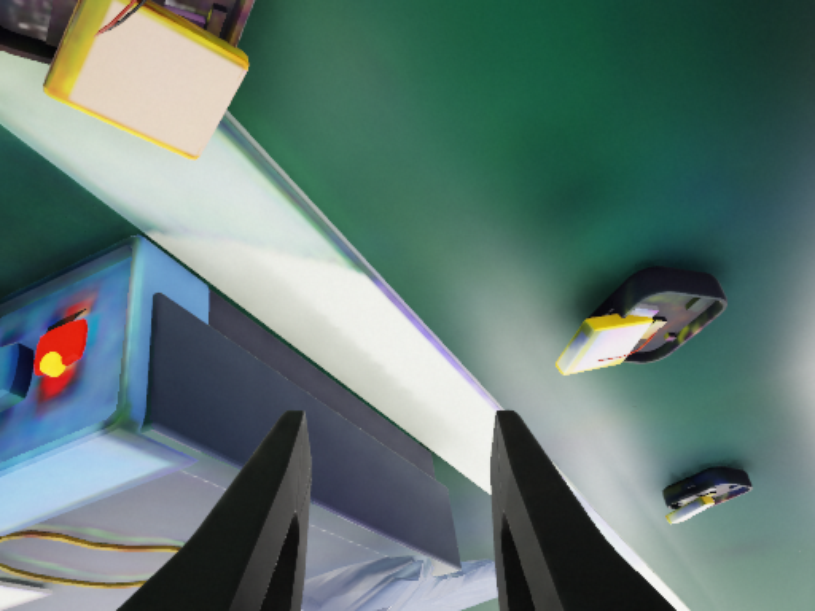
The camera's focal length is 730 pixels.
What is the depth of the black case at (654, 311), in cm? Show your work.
Real span ≈ 6.0 cm
Endpoints: (579, 372), (704, 272)
Apparent span = √((704 − 579)² + (372 − 272)²) = 160 px
Depth = focal length × real span / apparent span = 730 × 6.0 / 160 = 27.4 cm
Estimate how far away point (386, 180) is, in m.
0.215
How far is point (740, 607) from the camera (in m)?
1.029
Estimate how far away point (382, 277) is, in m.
0.255
